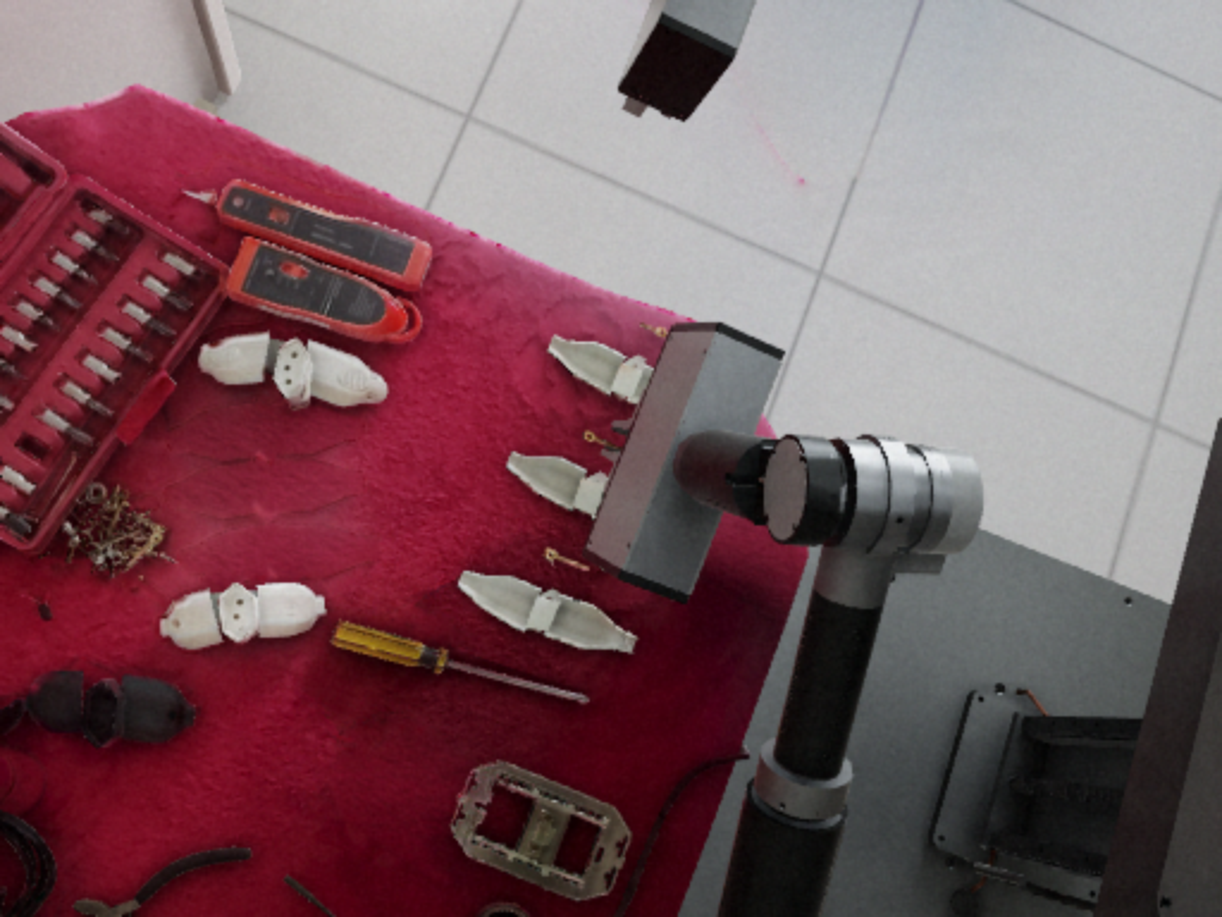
[request] How wide is the orange cable tester located at <371, 321> from the gripper's point of view? Tell me briefly.
[reply] 4.1 cm, roughly.
[request] What is the maximum extent of the orange cable tester located at <371, 321>? Tell me briefly.
[reply] Looks like 13.3 cm.
